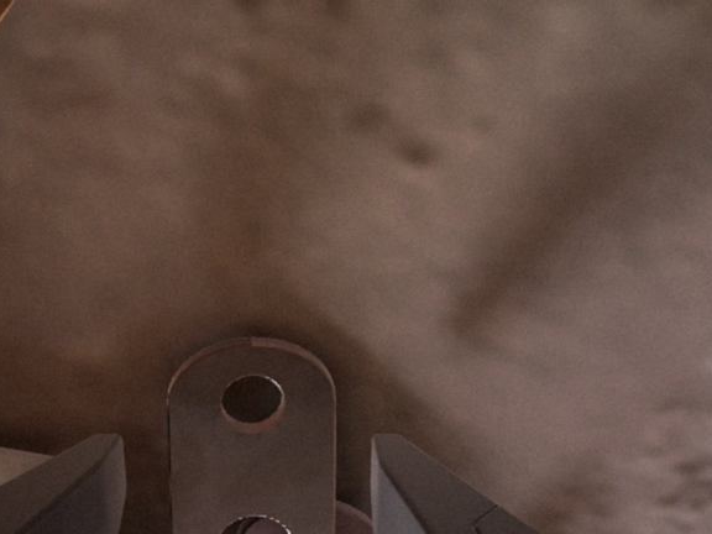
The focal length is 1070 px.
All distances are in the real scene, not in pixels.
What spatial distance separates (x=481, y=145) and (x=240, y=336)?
0.05m

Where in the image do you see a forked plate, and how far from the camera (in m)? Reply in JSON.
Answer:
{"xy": [288, 485], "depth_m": 0.167}

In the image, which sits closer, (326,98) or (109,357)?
(326,98)

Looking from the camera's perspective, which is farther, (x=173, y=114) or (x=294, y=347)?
(x=294, y=347)

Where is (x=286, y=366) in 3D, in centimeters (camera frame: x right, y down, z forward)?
(-1.0, 1.5, 16.0)

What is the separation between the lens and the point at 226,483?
166 mm

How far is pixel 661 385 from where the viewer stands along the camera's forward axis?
0.16m

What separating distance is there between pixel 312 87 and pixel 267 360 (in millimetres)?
44

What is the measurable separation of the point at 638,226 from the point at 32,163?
0.273 ft

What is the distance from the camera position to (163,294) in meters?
0.16

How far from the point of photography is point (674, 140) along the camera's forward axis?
13.7 centimetres

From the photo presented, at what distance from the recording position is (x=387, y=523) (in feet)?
0.47

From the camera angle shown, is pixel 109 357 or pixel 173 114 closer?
pixel 173 114

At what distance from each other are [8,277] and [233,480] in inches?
1.83

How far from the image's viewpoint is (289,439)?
165 mm

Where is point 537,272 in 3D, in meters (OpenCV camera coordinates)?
(0.025, 0.001, 0.152)

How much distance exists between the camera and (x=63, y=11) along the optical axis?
0.13m

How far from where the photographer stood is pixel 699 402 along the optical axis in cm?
16.4
